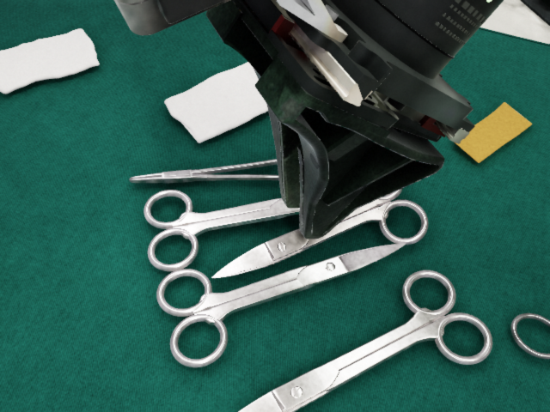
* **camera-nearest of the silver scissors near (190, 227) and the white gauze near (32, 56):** the silver scissors
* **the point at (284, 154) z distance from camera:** 0.26 m
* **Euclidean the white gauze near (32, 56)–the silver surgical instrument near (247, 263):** 0.24 m
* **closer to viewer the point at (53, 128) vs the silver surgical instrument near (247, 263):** the silver surgical instrument near (247, 263)
